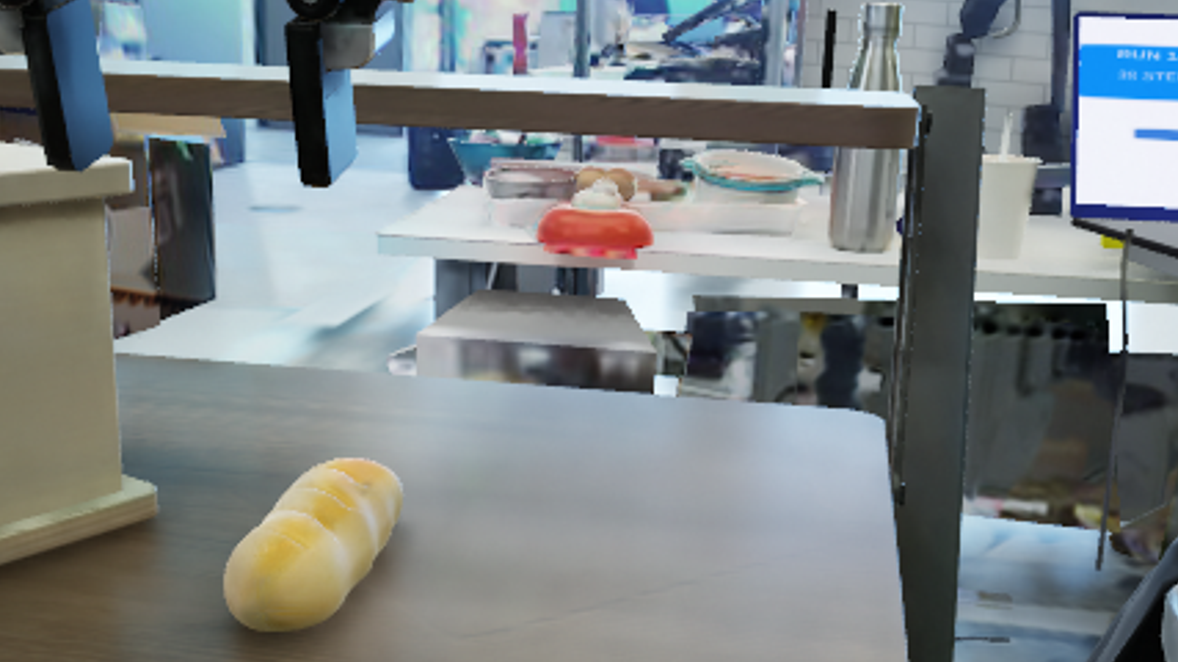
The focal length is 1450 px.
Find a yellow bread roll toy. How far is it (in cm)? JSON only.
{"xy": [310, 525], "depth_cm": 38.9}
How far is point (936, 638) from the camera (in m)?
0.557
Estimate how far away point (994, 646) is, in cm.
205.7
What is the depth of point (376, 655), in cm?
36.8
